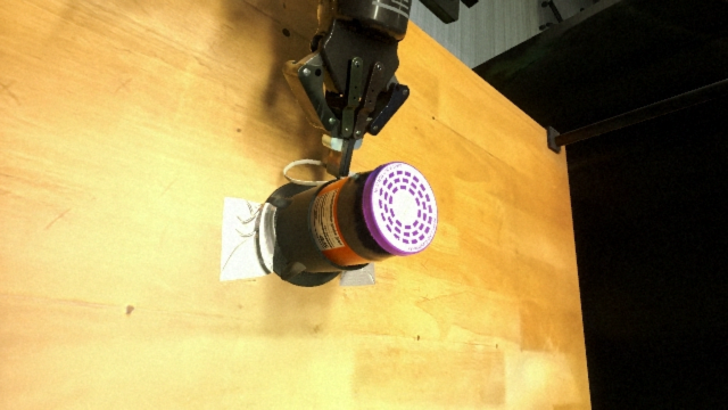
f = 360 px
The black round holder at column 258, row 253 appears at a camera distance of 31.6 cm.
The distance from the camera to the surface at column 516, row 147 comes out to 67.0 cm.
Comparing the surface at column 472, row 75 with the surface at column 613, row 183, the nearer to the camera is the surface at column 472, row 75.
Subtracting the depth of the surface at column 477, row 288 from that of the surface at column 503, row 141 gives 13.5 cm.
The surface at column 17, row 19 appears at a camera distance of 24.6 cm.
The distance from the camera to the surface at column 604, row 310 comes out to 71.3 cm.
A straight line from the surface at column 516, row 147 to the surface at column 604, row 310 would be 37.3 cm long.
